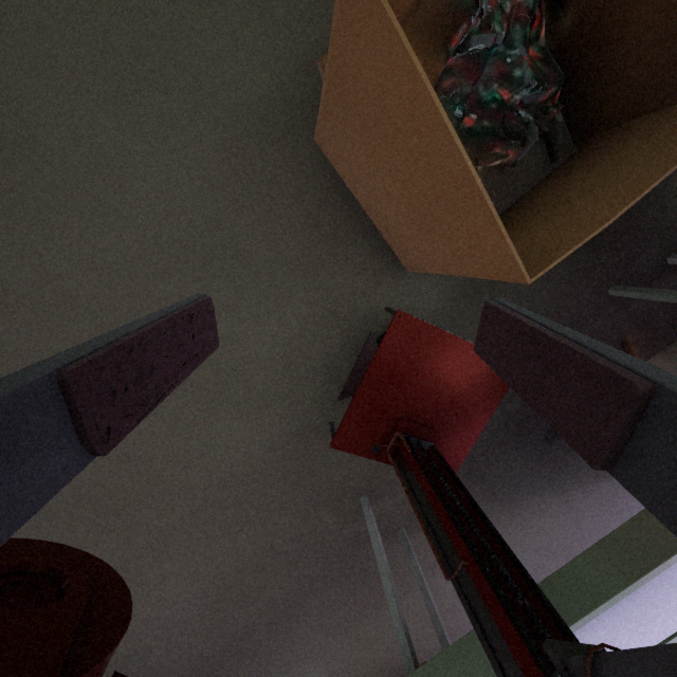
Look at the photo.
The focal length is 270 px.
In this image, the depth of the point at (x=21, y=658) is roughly 6.1 centimeters.
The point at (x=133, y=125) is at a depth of 85.7 centimeters.
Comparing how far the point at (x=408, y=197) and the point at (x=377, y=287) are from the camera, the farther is the point at (x=377, y=287).
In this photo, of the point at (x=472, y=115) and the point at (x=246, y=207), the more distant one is the point at (x=246, y=207).
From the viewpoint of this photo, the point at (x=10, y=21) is 75.4 centimeters away.
